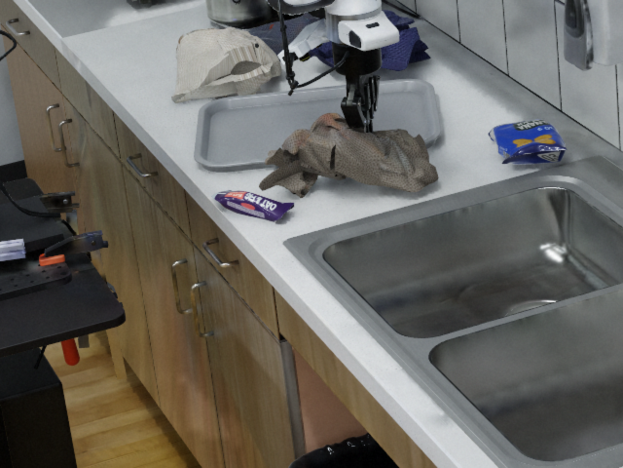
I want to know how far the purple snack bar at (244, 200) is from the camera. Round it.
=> 3.3 m
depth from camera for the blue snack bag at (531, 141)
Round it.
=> 3.4 m
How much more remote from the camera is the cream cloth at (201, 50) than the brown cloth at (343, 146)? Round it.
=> 0.5 m
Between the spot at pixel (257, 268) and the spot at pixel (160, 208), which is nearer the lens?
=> the spot at pixel (257, 268)
